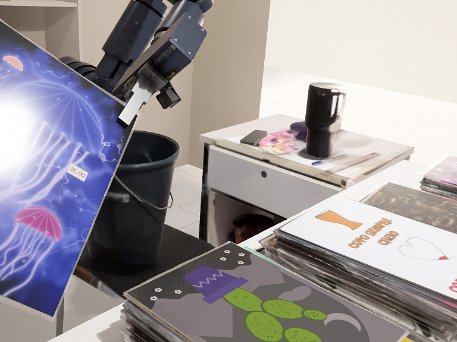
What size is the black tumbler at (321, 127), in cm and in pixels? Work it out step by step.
Real size ≈ 22.0 cm
Edges: (316, 156), (329, 82)
Size in the image = sqrt((329 - 316)^2 + (156 - 82)^2) = 75 px
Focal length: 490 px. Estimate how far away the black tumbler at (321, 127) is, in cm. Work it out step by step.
Depth = focal length * real size / size in the image = 490 * 22.0 / 75 = 143.7 cm
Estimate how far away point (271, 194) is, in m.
1.457
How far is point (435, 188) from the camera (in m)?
1.047
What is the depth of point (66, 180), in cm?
56.2
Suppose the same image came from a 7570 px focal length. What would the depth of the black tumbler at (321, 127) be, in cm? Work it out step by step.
Depth = focal length * real size / size in the image = 7570 * 22.0 / 75 = 2220.5 cm
